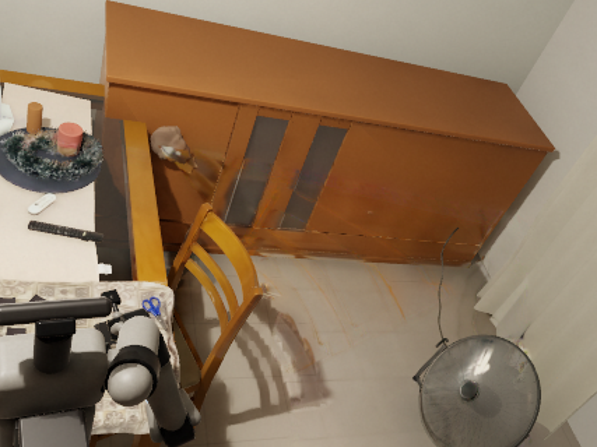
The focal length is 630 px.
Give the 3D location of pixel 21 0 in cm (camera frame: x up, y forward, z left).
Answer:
(96.0, 282.4, 118.9)

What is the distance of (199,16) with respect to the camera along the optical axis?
9.921 ft

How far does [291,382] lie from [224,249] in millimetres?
940

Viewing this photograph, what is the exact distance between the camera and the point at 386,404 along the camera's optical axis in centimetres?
291.9

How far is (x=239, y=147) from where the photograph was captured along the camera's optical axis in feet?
9.334

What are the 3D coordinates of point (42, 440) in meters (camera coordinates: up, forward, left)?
(-0.380, 1.131, 0.445)

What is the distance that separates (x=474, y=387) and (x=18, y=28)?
2.564 metres

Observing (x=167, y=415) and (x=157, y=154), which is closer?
(x=167, y=415)

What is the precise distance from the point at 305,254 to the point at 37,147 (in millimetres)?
1545

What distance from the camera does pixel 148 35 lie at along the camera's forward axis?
9.077 ft

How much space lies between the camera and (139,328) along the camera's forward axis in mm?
1313

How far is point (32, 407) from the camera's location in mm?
1173

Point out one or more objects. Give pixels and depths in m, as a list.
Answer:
- black remote control (52, 226): 2.098 m
- chair (202, 377): 2.248 m
- cream table runner (69, 263): 2.034 m
- dark round placemat (16, 179): 2.212 m
- thick pink candle (73, 132): 2.332 m

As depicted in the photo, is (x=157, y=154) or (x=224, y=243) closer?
(x=224, y=243)

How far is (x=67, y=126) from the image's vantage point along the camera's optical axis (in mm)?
2342

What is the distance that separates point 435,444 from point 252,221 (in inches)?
54.34

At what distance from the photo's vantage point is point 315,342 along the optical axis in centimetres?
305.8

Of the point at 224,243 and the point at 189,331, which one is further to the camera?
the point at 189,331
